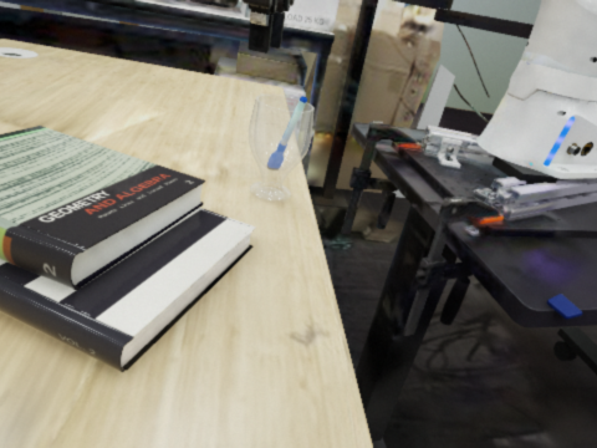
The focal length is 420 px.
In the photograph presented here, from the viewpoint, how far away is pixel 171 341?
0.356m

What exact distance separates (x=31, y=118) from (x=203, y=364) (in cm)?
58.9

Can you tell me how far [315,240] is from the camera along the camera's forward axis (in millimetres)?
537

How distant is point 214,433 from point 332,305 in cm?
17.9

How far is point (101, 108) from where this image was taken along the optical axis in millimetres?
811

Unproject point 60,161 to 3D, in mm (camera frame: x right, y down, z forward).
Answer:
(-261, -69, 472)

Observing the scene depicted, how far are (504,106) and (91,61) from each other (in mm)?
991

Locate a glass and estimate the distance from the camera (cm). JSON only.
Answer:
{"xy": [276, 131], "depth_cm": 54.1}

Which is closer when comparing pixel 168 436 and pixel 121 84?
pixel 168 436

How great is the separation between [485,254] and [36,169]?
1.674 feet

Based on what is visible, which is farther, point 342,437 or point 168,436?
point 342,437

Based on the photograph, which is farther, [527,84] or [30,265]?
[527,84]

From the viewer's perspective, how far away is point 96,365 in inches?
12.77

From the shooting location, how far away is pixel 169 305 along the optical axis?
356 mm

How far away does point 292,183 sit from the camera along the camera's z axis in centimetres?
67.6

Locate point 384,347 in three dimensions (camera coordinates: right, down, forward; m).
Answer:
(0.173, 0.248, 0.844)

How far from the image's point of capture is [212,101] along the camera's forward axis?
3.257 feet

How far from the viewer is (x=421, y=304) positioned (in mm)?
614
